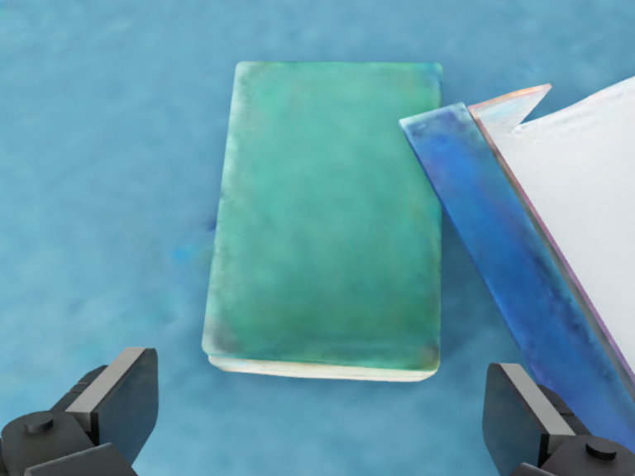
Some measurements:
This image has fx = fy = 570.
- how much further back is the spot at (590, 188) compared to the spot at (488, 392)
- 7 centimetres
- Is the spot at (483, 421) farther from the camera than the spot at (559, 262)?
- no
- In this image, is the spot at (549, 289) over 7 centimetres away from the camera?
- yes
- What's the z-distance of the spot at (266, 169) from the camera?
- 19 centimetres
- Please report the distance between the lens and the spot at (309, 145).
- 19 centimetres
